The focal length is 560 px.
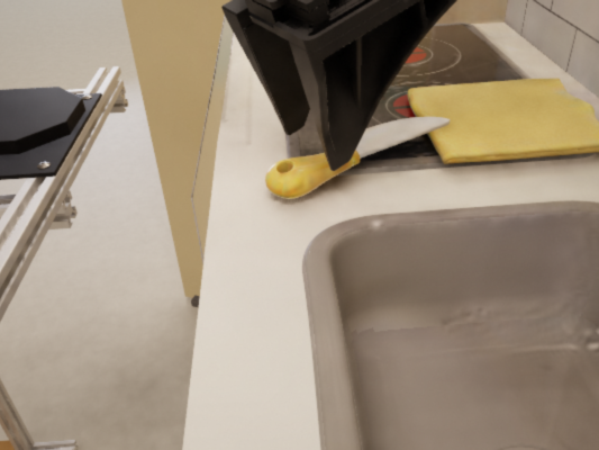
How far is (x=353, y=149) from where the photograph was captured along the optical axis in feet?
0.98

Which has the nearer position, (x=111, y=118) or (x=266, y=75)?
(x=266, y=75)

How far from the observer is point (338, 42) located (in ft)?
0.78

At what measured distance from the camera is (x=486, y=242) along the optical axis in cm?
29.8

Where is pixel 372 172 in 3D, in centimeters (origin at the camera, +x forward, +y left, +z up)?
(34.3, -4.4, 3.2)

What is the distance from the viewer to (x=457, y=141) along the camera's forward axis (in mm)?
347

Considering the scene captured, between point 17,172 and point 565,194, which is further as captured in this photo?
point 17,172

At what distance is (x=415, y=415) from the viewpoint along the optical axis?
0.911 feet

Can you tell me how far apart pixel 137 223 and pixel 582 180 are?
1.33 meters

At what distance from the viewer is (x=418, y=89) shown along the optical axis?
41.6cm

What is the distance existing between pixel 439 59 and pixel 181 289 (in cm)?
94.0

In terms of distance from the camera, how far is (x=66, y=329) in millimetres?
1204

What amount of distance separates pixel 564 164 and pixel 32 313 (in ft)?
3.94

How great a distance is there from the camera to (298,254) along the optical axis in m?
0.28

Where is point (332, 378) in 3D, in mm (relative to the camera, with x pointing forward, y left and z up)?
(210, -12, -57)

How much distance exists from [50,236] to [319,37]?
4.668 ft

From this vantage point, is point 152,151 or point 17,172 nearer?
point 17,172
